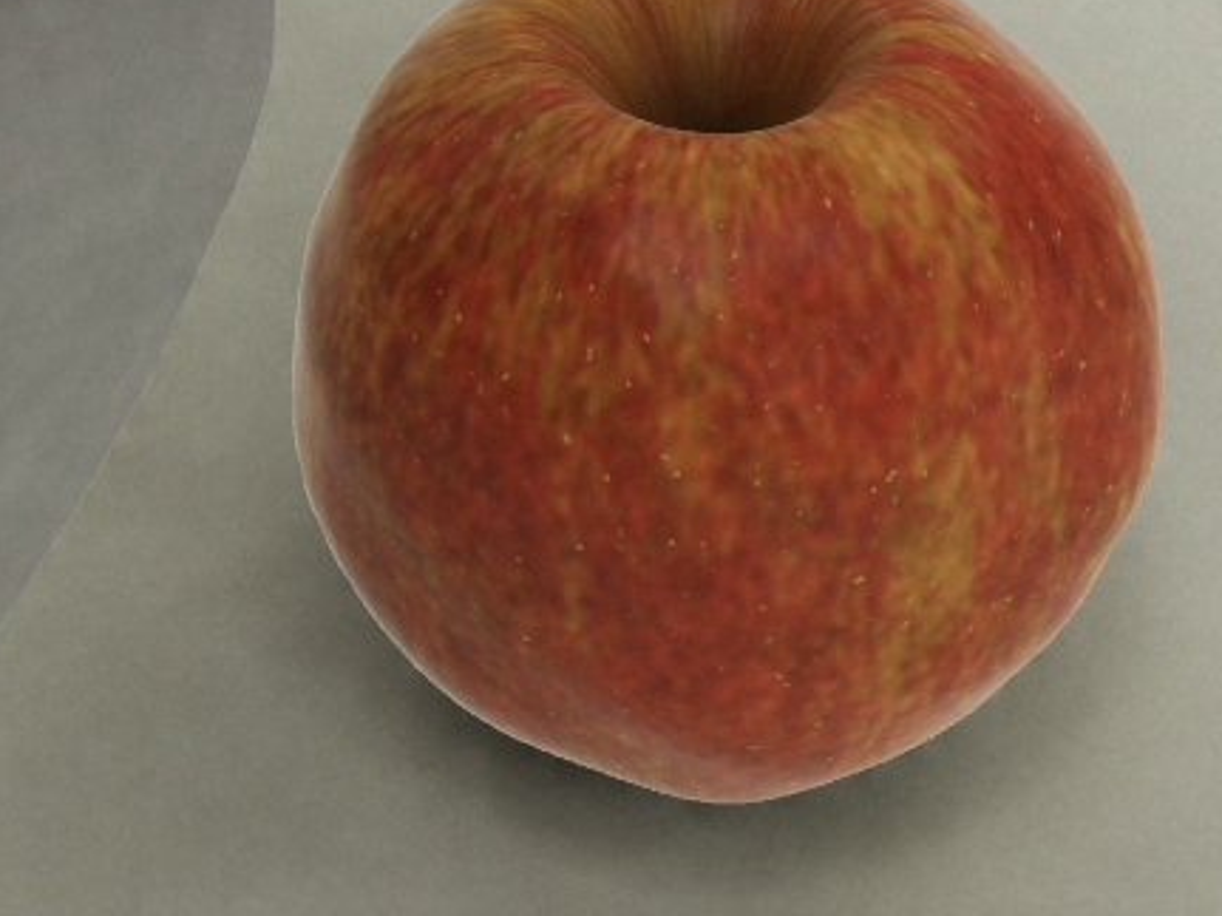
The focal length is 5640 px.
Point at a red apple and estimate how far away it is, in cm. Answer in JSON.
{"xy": [837, 401], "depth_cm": 46.5}
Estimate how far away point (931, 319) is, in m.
0.468
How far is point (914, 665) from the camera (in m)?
0.481
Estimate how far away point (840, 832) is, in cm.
51.1
